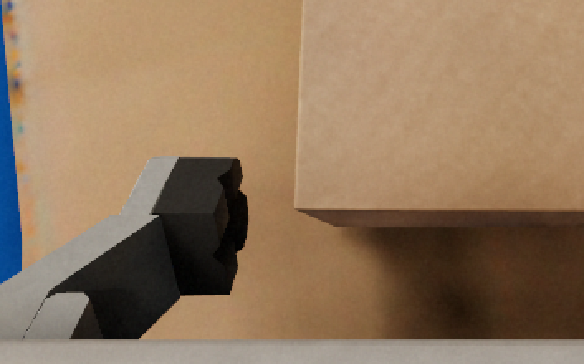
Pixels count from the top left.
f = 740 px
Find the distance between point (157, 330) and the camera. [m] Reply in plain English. About 0.195 meters from the camera.
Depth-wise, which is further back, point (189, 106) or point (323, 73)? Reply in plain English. Looks like point (189, 106).
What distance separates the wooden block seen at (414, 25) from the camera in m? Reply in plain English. The depth is 0.131 meters.
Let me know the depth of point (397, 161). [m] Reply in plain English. The depth is 0.129 meters.
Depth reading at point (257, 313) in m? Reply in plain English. About 0.191 meters from the camera.
